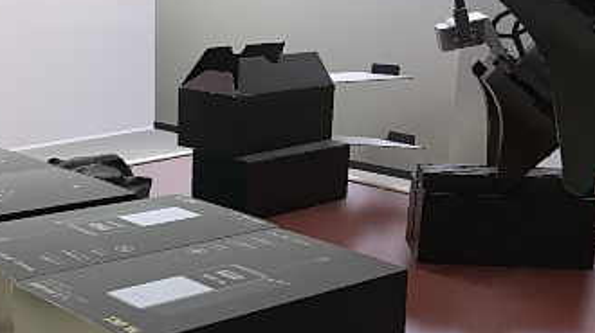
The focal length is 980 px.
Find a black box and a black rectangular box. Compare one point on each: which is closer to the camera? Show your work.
Black box: at (233, 112), depth ~ 111.2 cm
Black rectangular box: at (520, 234), depth ~ 98.2 cm
Comparison: 98.2 < 111.2
Closer to the camera: black rectangular box
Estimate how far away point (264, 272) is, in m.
0.505
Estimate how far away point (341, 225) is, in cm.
112.8
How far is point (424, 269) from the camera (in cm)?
98.2
